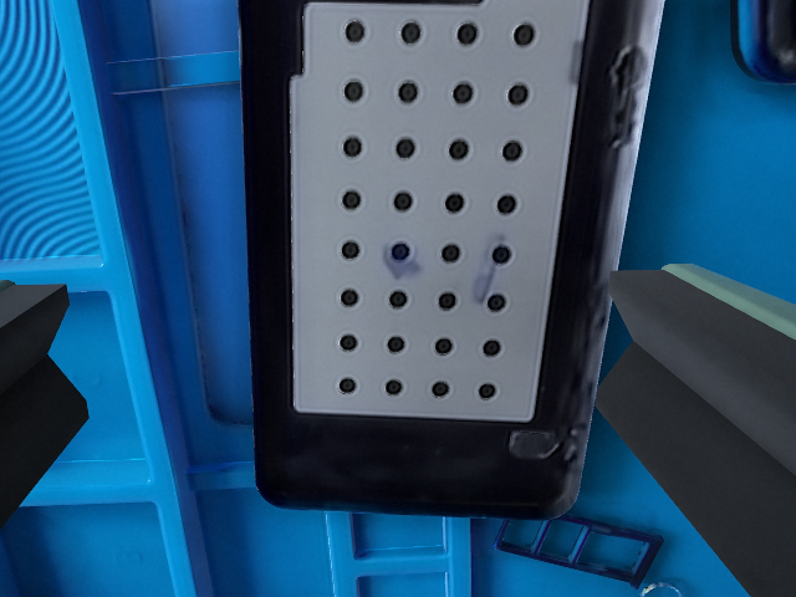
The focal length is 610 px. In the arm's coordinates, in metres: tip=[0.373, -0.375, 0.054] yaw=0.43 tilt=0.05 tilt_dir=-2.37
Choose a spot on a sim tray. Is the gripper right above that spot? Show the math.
Sim tray: at (646, 557)
Going straight down, the gripper lands at: (346, 275)
Gap right in the picture ≈ 0.070 m
Gap up in the picture ≈ -0.073 m
Picture right, in the arm's axes = (cos(yaw), sin(yaw)) = (cos(0.43), sin(0.43)) = (0.909, 0.417)
Picture up, in the arm's axes = (-sin(yaw), cos(yaw)) = (-0.417, 0.909)
Move = gap right * picture right + gap up * picture up = 0.070 * (0.909, 0.417) + (-0.073) * (-0.417, 0.909) = (0.094, -0.037) m
New position = tip + move = (0.373, -0.375) + (0.094, -0.037) = (0.467, -0.412) m
Length of the move = sqrt(0.094^2 + (-0.037)^2) = 0.101 m
Lined up (within 0.02 m)? 0.101 >= 0.02, so no
